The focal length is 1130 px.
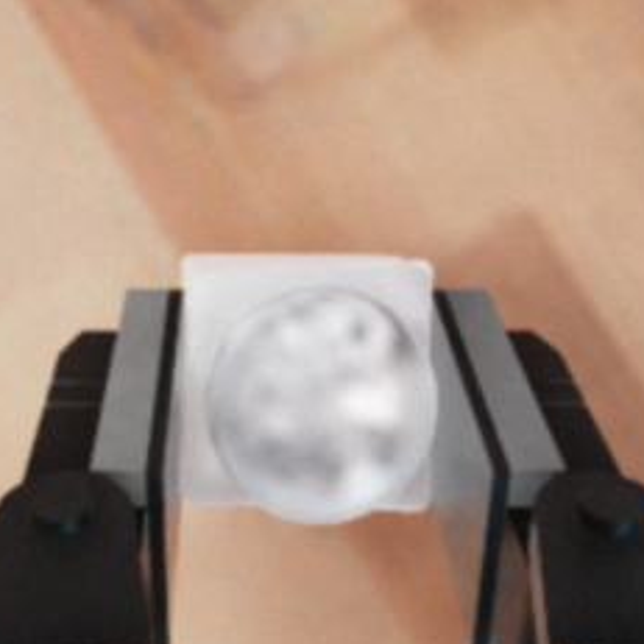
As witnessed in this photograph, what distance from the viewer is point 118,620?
0.279 ft

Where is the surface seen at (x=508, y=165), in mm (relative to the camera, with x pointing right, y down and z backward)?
(34, -28, -205)

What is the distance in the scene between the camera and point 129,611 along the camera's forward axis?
8.6 cm

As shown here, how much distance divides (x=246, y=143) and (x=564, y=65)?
6.0 centimetres

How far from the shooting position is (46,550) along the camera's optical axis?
9.1cm

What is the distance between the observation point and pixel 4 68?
0.197m

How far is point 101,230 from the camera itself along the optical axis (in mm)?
199

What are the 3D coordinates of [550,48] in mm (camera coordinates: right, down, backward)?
(42, -50, -206)

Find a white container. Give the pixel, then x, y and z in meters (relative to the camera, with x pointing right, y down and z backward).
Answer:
(294, 414), at (-0.003, 0.008, -0.103)

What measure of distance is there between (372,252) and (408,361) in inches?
3.91

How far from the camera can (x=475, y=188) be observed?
20.5 centimetres

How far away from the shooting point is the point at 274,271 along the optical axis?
0.389 ft

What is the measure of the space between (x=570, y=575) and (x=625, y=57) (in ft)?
0.455

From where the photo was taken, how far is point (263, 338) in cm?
10.4

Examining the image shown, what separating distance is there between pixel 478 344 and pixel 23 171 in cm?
10.7
